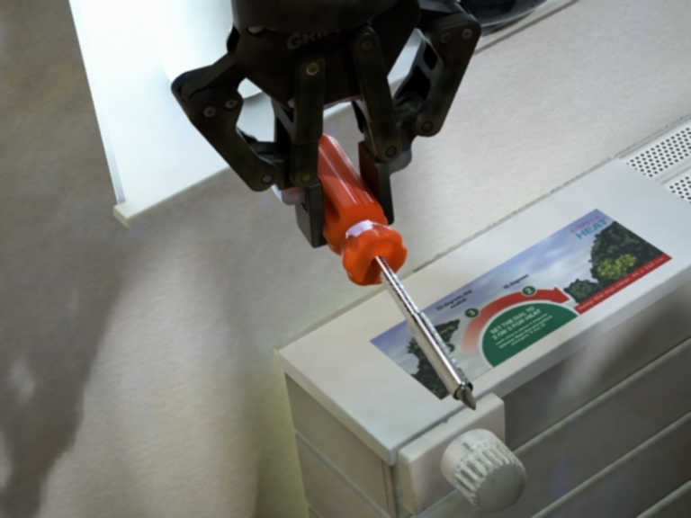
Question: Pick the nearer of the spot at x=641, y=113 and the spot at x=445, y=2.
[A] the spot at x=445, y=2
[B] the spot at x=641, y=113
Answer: A

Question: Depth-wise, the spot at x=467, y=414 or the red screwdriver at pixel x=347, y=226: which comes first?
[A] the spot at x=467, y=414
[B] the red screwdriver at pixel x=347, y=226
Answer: B

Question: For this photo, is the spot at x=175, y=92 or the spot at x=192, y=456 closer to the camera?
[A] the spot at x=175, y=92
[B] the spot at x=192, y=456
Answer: A

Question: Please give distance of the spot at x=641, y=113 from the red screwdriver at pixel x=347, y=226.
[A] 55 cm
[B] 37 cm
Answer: A

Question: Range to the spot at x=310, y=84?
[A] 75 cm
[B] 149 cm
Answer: A

